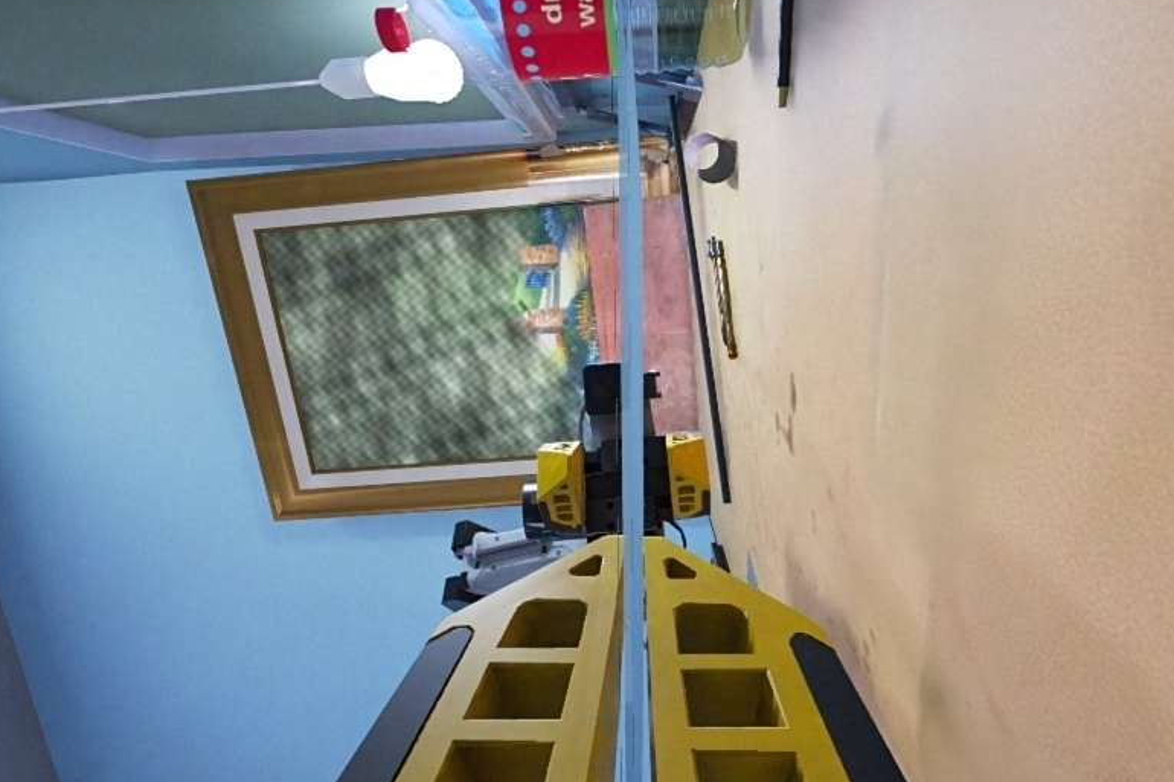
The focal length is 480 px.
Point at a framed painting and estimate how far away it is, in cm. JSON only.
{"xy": [388, 285], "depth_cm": 118.7}
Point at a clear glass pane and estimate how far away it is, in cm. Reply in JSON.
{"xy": [622, 80], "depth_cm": 6.2}
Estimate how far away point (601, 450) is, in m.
0.37
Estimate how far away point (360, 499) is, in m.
1.29
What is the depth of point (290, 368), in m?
1.23
